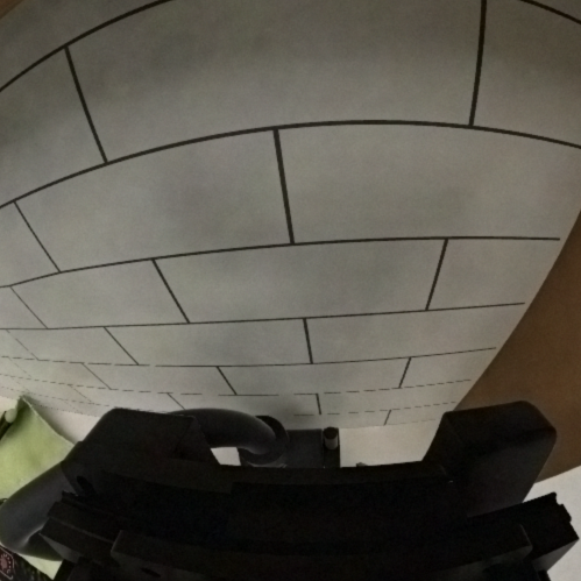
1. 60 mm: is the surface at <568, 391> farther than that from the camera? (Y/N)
Y.
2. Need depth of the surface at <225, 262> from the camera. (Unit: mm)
104 mm.
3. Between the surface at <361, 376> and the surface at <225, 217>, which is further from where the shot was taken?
The surface at <361, 376>.
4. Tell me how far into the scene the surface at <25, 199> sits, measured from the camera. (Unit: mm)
82 mm.
